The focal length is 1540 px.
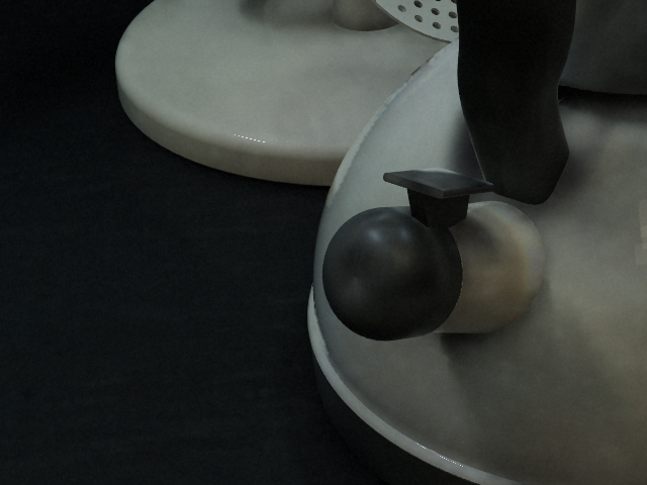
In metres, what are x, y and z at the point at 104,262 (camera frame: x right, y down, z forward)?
(-0.049, 0.004, 0.346)

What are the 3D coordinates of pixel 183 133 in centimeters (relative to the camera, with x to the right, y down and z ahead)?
(-3.5, -2.7, 38.0)

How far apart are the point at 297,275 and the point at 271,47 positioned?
0.090 metres

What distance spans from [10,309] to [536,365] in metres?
0.134

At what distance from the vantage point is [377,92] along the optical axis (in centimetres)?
38.1

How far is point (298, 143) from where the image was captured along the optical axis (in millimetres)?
366

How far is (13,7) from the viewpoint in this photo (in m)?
0.475

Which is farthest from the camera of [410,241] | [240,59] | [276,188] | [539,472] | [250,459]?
[240,59]

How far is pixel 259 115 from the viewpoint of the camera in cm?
37.8

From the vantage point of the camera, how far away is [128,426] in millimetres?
295

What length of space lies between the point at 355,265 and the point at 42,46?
24.7cm

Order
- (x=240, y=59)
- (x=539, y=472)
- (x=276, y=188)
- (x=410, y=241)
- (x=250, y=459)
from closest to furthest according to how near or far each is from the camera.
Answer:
(x=410, y=241), (x=539, y=472), (x=250, y=459), (x=276, y=188), (x=240, y=59)

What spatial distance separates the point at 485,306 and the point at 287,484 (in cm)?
6.3

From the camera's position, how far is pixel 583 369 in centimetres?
24.2

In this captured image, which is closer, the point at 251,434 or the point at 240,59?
the point at 251,434

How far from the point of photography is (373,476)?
279 millimetres

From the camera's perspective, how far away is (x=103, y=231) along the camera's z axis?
357 millimetres

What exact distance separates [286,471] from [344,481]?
1.1cm

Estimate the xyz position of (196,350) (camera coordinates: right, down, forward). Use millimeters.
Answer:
(-26, 22, 315)

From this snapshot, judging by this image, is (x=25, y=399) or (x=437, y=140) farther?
(x=25, y=399)

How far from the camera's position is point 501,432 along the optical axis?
9.86 inches

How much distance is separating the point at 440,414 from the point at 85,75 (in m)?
0.208

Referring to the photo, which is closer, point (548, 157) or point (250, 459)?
point (548, 157)
